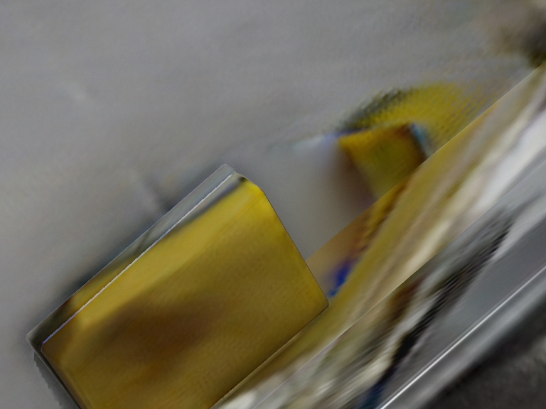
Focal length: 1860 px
Estimate depth: the point at (316, 375). (Unit: cm) -> It's about 66.4cm away.
So how far away from us is the point at (344, 302) in this picture (cm)? -> Roughly 68.5cm from the viewpoint.
Distance of the point at (218, 370) relative to the point at (313, 273) (cm)? -> Around 5.8cm.
Find the distance between the point at (218, 370) and the camera. (Unit: cm) -> I'd say 67.1cm.
quick q: the point at (530, 169) under 30cm from the cam? True or false? -> false
From this vantage point, how far off is the point at (458, 202) (cm)? -> I'd say 69.7cm.
